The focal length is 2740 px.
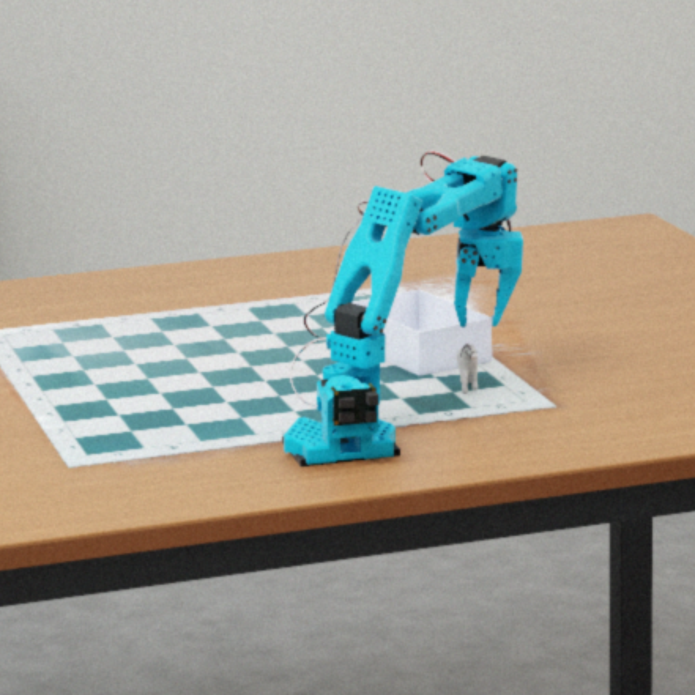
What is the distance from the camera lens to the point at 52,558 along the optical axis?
8.119ft

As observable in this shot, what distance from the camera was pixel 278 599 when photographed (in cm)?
430.1

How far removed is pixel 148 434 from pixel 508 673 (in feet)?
4.526

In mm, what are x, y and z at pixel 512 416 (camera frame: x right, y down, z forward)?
(167, 70, 2771)

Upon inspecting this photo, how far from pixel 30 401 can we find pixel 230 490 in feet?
1.205

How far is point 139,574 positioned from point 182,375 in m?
0.426

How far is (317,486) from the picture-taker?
101.76 inches

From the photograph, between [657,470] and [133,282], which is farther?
[133,282]

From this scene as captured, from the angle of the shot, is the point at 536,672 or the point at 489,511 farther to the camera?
the point at 536,672

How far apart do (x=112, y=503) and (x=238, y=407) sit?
298mm

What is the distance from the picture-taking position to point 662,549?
14.649 feet

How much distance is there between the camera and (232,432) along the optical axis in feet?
8.990

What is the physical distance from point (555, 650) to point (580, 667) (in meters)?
0.075

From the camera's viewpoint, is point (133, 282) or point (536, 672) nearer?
point (133, 282)

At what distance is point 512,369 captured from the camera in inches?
115.29

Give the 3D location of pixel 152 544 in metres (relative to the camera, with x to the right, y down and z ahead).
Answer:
(-0.178, 0.180, 2.500)

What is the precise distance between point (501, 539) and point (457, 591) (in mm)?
242

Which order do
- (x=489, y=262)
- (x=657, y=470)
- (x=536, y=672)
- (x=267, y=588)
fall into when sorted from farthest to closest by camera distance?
(x=267, y=588)
(x=536, y=672)
(x=489, y=262)
(x=657, y=470)

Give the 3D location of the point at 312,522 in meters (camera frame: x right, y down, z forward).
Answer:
(-0.032, 0.162, 2.542)

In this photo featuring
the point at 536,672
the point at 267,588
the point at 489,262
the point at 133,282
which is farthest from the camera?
the point at 267,588

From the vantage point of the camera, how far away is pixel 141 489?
8.500ft

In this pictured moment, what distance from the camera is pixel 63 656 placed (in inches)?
161.64

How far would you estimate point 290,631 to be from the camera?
4175 mm
